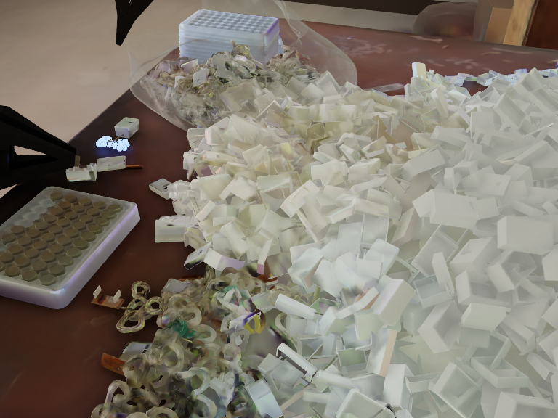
**Tell me the distance between the camera and the white box located at x=89, y=173. Tell me briefly.**
Somewhere near 57 cm.

**Find how much deeper the surface at x=48, y=210 is than the surface at x=556, y=178 in this image. Tell me briefly.**
10 cm.

**Depth estimate for the surface at x=230, y=192, please. Tell me briefly.**
48 cm, roughly.

**How much distance separates the camera from the surface at x=33, y=302? Tell me briefly.**
43 cm, roughly.

**How far is the surface at x=279, y=267 from where the picture was taken? Tell me briefly.**
About 44 cm from the camera.

**Determine whether the surface at x=301, y=274 is located at a distance greater than 20 cm from the camera. Return a boolean.**
True

**The surface at x=405, y=315 is how far from the camera? Answer in a sentence.**
The surface at x=405, y=315 sits about 36 cm away.

**Between the surface at x=301, y=274 and the white box located at x=89, y=173, what's the distance? Tell me briefly.**
~28 cm

